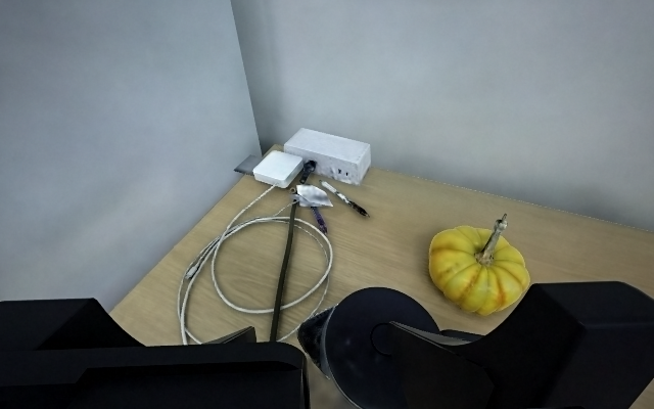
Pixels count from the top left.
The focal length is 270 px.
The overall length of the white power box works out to one hundred ninety-two millimetres.
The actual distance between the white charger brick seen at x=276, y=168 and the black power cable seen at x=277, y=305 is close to two hundred eighty-four millimetres.
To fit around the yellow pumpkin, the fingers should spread one hundred twenty-three millimetres.
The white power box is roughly ninety-five millimetres across.
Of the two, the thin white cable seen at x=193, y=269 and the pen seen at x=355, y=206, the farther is the pen.
